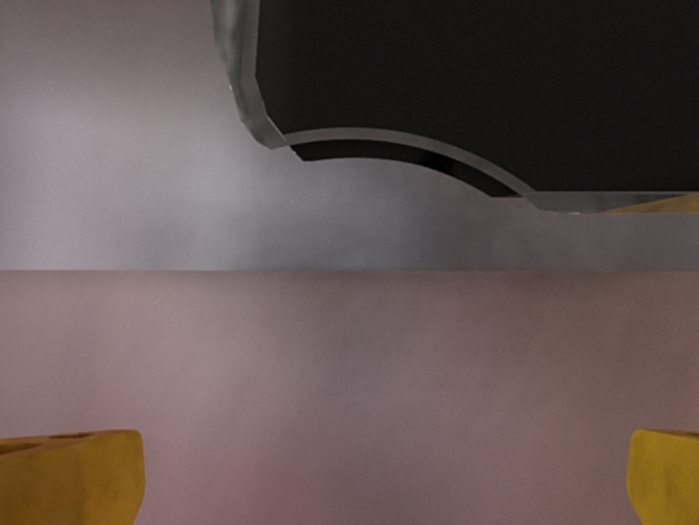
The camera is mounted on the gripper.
**Determine whether point <149, 119> or point <643, 350> is closer to the camera.**
point <149, 119>

**How much distance separates the camera from point <203, 293> (cm)? Leave out the unit.**
16.8

**Give me the range from the camera to point <63, 448>. In cm, please. Leave out the unit.**
7.0

**Give me the depth of point <484, 503>. In cm, please. Leave out the unit.**
18.1

